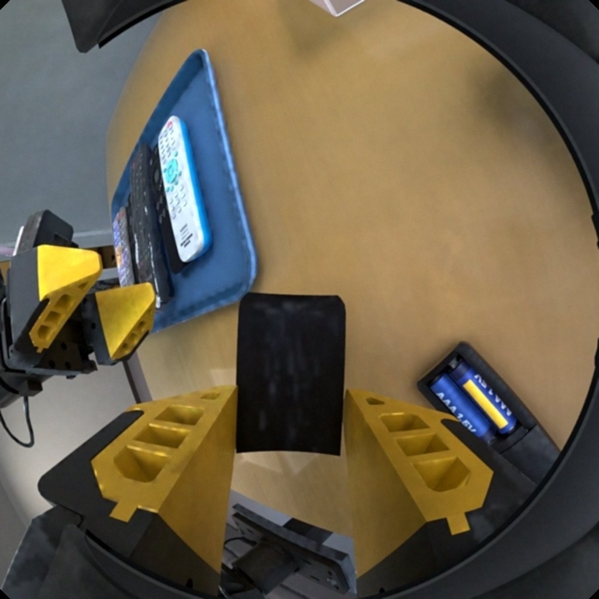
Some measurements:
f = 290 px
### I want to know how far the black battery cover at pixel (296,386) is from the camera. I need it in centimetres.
10 cm

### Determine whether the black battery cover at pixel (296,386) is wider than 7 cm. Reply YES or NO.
NO

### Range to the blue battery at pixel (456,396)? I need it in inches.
5 in

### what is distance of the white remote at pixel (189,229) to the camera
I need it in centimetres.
22 cm

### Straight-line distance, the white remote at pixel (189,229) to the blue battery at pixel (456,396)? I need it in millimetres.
225 mm

